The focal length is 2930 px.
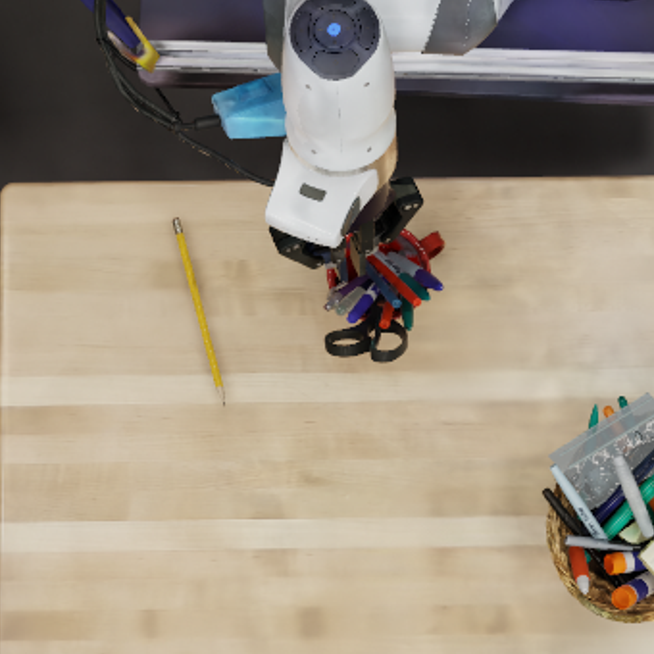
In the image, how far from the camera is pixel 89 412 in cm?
263.8

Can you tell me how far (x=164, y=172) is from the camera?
3.629 metres

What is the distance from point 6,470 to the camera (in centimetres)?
263.0

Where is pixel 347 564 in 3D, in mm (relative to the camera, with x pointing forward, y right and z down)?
(2616, 18, 211)

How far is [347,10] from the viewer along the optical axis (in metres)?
2.202

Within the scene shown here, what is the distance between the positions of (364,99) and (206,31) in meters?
0.601

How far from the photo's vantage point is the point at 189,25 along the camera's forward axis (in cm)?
278.8

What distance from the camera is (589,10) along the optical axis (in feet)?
9.161

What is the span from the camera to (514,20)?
279.0 cm

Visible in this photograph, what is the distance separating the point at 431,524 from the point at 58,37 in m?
1.244

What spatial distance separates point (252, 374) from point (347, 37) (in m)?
0.525

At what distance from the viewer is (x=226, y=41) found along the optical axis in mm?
2786

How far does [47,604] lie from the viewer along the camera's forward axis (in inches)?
102.75

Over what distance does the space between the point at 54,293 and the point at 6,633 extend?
12.12 inches

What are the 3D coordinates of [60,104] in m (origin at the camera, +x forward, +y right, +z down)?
(3.644, -0.331, -0.276)

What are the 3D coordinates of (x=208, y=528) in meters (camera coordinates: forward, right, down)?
(2.621, -0.105, 0.179)
